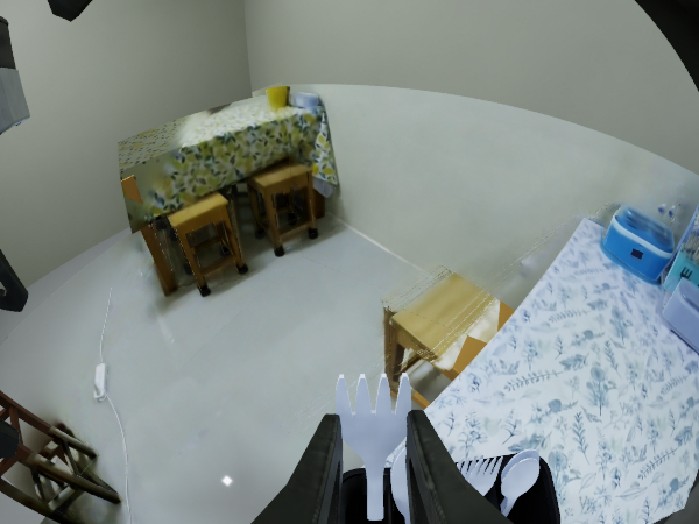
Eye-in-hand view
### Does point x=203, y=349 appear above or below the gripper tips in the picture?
above

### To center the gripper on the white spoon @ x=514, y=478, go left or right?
right

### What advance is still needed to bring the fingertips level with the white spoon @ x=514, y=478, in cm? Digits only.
4.1

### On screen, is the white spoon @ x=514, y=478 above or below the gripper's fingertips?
below

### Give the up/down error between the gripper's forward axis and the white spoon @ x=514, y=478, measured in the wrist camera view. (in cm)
16.1 down

